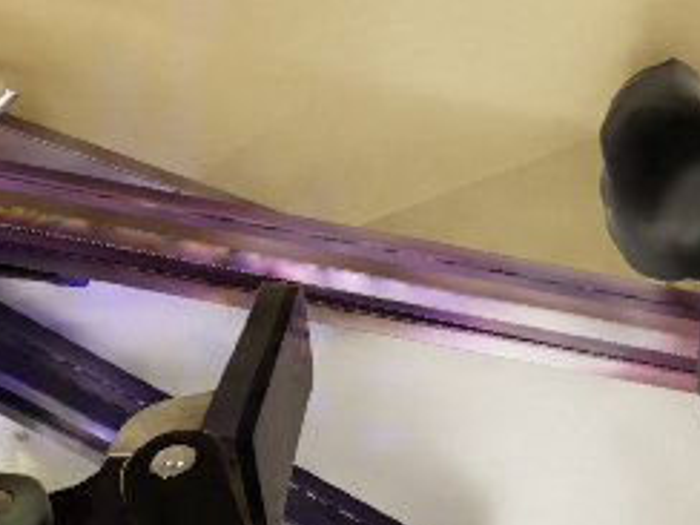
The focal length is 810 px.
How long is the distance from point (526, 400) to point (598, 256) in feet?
0.226

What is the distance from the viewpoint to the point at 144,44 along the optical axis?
0.260m

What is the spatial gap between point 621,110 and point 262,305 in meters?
0.116

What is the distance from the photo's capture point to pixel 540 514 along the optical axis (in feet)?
1.175

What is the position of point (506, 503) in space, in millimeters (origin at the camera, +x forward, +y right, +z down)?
(357, 69, 104)

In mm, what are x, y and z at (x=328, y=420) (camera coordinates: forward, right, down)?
(343, -7, 63)

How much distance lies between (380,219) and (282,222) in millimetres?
35

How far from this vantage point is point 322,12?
24.0 centimetres

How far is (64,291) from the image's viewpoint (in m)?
0.323

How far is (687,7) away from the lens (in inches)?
8.43

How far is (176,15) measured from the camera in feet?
0.824

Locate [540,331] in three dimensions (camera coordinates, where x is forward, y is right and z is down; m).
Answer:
(0.263, 0.063, 0.023)

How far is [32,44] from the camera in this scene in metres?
0.268

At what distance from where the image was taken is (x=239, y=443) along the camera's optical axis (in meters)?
0.110

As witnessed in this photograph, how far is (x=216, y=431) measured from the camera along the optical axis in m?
0.110
